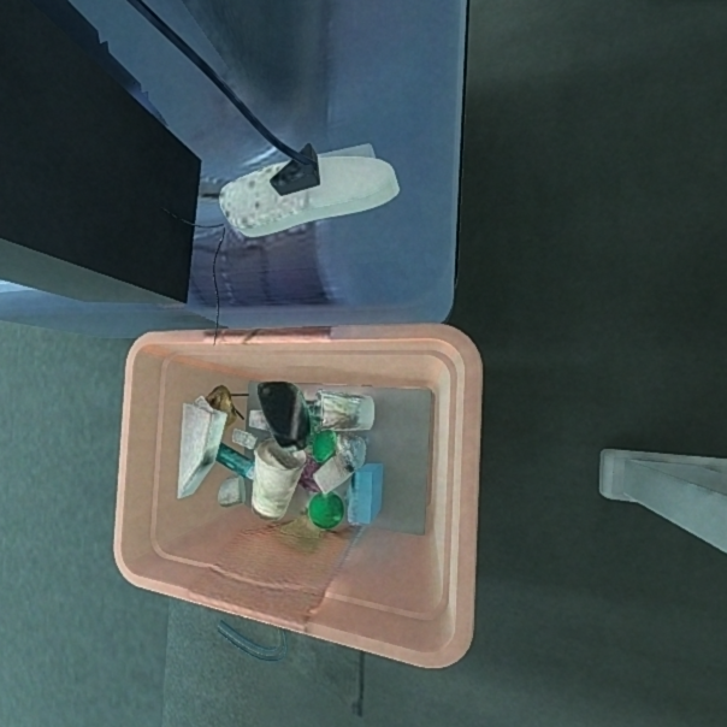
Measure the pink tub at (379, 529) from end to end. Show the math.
Physical size ≈ 30.5 cm
Opposite edges: (292, 630), (303, 327)
Size in pixels = √((303 - 292)² + (630 - 327)²) = 303 px
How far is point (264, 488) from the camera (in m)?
0.49
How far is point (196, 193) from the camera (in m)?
0.35
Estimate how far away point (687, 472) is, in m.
0.43
